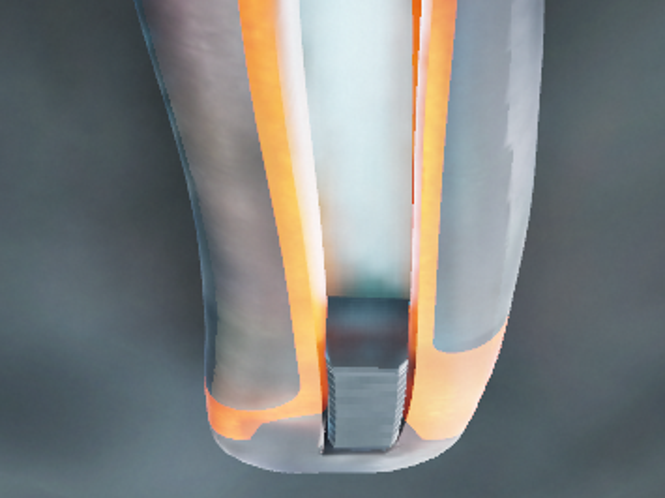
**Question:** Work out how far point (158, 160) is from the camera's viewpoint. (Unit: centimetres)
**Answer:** 16.9cm

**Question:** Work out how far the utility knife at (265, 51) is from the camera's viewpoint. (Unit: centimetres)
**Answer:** 10.3cm

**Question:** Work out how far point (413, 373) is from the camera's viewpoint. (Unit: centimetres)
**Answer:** 15.8cm

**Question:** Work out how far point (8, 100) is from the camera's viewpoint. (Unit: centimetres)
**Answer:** 16.2cm

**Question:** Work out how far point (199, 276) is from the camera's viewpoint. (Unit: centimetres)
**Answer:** 18.6cm

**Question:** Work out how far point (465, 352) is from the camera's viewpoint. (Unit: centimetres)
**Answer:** 15.3cm

